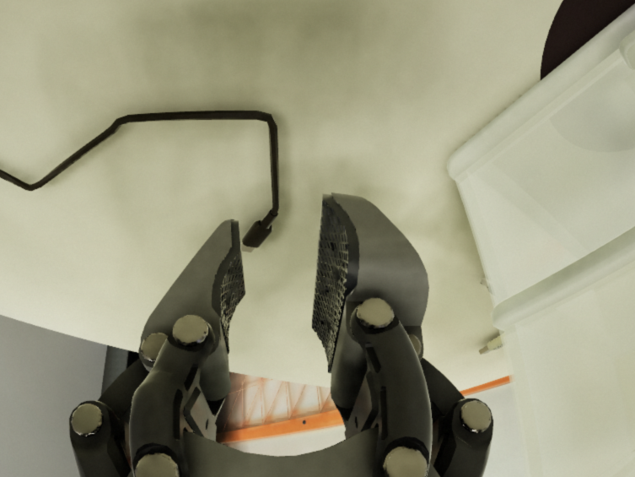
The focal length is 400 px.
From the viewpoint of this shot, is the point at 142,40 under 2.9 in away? No.
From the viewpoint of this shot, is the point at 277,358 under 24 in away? Yes.
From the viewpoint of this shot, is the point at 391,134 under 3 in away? No.
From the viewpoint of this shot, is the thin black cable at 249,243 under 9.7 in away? Yes.
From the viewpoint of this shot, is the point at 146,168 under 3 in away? No.
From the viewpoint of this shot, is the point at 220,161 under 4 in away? No.
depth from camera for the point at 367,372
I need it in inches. 3
